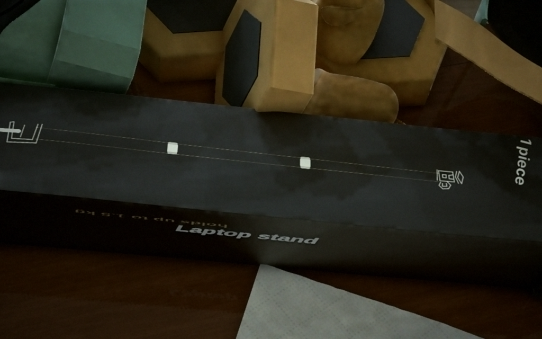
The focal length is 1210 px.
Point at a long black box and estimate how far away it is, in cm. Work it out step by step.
Location: (204, 164)
Endpoints: (263, 264), (279, 111)
Size in the image = sqrt((279 - 263)^2 + (264 - 111)^2) = 154 px
Actual size: about 10.1 cm
Distance = focal length * actual size / size in the image = 1210 * 10.1 / 154 = 79.4 cm
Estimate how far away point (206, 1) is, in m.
0.892
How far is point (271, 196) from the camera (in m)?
0.760
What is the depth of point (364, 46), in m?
0.872
